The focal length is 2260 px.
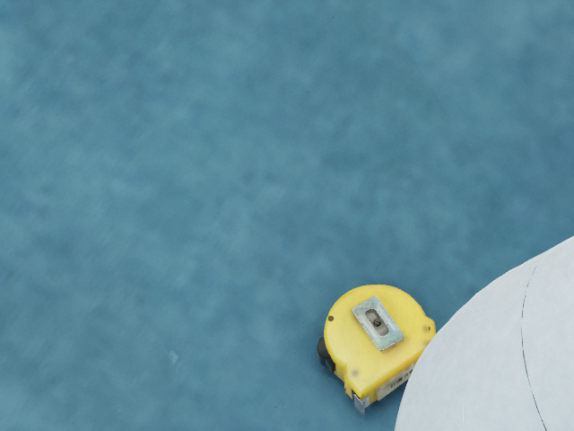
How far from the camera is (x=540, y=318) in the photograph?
70.7cm

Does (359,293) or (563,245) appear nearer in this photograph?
(563,245)

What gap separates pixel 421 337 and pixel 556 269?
0.627 metres

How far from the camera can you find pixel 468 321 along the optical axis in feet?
2.431

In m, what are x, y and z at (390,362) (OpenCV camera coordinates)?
(0.061, 0.086, 1.334)

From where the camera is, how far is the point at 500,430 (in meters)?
0.711

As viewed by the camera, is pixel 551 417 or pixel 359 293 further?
pixel 359 293

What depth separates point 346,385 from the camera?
1.339 metres

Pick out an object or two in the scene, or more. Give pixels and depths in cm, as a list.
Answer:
- yellow tape measure (354,338): 134.2 cm

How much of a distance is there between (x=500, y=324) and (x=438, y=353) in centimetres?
3.4

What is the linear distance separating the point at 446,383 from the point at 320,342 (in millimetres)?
614

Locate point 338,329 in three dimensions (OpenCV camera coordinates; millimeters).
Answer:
(31, 67, 1346)

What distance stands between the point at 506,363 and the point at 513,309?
1.9cm

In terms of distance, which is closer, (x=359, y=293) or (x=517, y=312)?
(x=517, y=312)

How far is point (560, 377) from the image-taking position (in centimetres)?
69.5

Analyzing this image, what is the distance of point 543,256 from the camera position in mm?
735

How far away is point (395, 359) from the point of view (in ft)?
4.379

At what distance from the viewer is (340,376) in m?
1.354
